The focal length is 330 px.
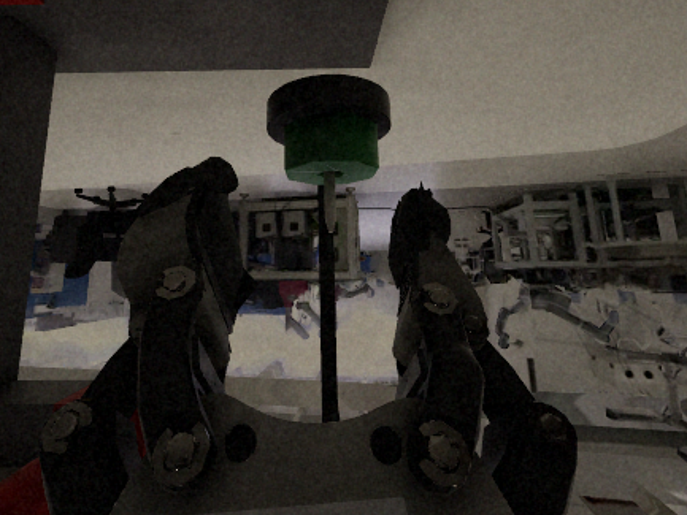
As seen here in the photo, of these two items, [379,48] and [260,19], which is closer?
[260,19]

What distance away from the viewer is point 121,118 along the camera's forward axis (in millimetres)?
281

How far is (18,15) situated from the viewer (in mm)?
139

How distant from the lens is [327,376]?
22.3 centimetres

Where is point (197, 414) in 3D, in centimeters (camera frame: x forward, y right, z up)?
(6.0, -2.6, -2.6)

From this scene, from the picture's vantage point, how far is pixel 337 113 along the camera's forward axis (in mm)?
126

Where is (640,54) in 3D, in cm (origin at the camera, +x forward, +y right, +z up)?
(23.0, 20.0, 14.1)

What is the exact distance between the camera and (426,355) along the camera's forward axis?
0.079 metres

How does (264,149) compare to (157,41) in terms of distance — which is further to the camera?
(264,149)

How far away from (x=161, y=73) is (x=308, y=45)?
0.118 meters

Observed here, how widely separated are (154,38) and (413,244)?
18.5cm

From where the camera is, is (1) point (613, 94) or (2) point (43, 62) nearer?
(2) point (43, 62)

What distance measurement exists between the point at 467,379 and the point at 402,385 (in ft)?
0.104

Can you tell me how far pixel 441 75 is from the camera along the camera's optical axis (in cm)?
24.0

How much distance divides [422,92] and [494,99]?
67 millimetres

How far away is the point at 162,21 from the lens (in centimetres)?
15.1

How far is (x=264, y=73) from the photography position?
8.78 inches
